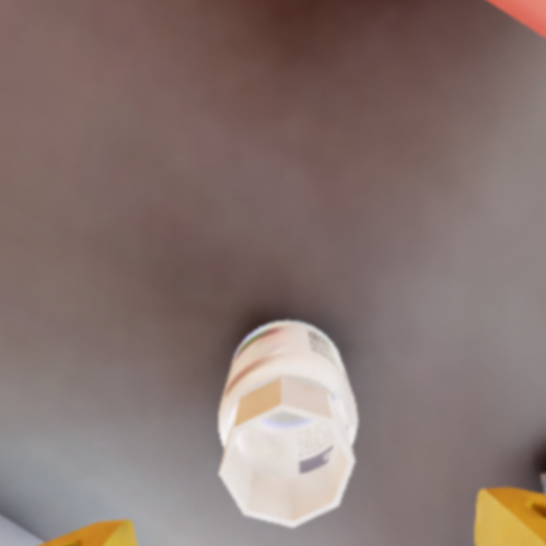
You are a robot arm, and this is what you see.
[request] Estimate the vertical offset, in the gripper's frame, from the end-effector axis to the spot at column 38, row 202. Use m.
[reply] Move 0.042 m up.
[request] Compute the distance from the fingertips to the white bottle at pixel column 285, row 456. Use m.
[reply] Around 0.060 m, I'd say.
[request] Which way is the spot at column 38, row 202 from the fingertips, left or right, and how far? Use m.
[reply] Around 0.075 m to the left.
